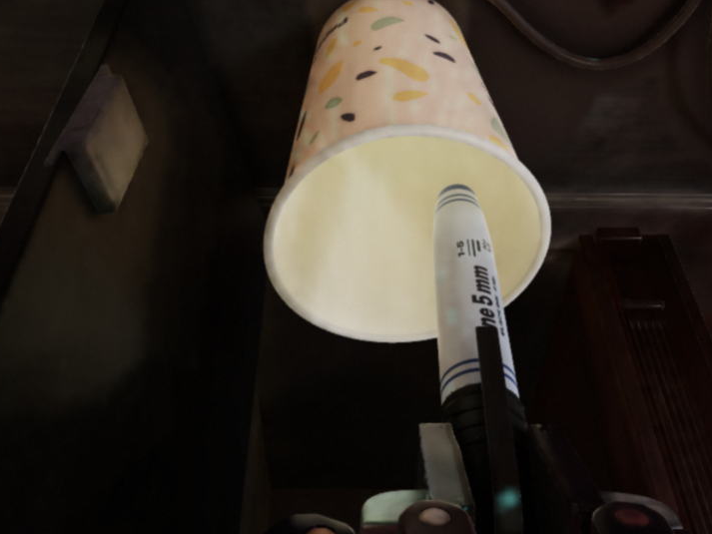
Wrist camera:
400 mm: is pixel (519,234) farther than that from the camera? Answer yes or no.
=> No.
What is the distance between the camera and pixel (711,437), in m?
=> 0.300 m.
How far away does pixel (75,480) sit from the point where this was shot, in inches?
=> 6.7 in.
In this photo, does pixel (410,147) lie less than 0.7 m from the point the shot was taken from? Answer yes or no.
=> Yes.
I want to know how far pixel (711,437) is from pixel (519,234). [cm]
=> 12.1 cm.
